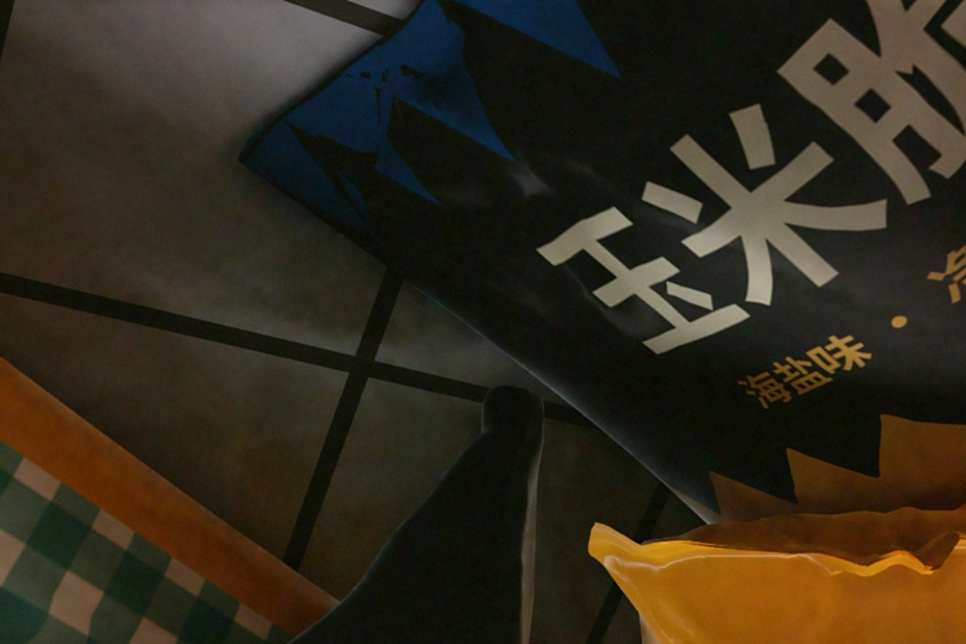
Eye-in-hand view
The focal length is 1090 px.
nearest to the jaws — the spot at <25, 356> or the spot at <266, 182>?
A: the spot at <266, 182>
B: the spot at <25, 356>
A: the spot at <266, 182>
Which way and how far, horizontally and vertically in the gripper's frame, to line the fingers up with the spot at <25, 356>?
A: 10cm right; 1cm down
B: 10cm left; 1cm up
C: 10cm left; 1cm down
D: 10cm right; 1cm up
B: 10cm left; 1cm up
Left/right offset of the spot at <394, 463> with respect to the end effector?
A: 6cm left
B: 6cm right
A: 6cm left
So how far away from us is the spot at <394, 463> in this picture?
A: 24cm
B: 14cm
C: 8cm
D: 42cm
B: 14cm
